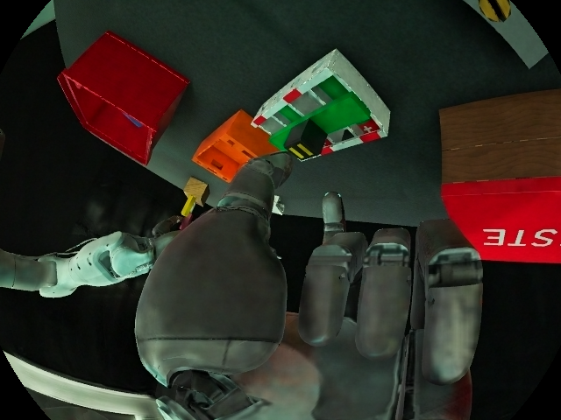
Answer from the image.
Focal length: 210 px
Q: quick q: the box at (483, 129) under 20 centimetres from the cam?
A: yep
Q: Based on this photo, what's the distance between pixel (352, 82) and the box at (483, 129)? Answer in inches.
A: Approximately 3.5 inches.
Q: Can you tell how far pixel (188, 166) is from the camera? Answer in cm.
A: 47.4 centimetres, roughly.
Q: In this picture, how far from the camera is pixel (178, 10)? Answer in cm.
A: Roughly 10.0 centimetres.
